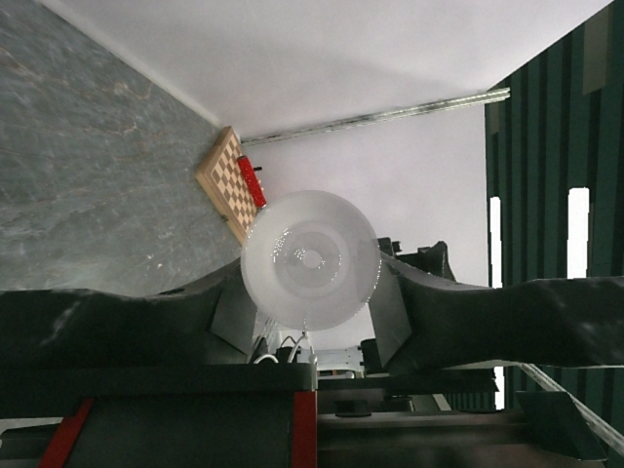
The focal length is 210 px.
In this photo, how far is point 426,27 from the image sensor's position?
16.37 inches

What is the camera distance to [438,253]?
0.27 meters

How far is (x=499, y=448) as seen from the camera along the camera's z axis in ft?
0.09

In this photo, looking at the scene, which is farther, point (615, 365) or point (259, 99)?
point (259, 99)

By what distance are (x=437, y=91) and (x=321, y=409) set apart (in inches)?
36.71

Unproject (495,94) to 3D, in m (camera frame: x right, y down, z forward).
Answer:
(0.663, -0.505, 0.745)

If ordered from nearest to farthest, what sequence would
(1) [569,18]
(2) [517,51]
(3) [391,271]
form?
(3) [391,271] → (1) [569,18] → (2) [517,51]

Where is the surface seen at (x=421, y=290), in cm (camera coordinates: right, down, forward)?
(3.7, 1.9, 7.0)

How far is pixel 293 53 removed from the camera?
0.43m

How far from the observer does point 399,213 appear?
33.93 inches

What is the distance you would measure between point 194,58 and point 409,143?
742mm

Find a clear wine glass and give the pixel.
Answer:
(303, 232)

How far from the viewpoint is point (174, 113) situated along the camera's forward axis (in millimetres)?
453

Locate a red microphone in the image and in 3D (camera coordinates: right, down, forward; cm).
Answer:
[245, 167], at (-22.1, -22.1, 68.3)

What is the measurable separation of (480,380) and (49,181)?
0.41 metres

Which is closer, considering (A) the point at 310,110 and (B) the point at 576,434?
(B) the point at 576,434

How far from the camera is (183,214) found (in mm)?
442

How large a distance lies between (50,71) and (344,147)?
756 mm

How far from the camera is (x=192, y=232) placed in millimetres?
461

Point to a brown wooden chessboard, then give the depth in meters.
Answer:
[226, 174], 0.602 meters
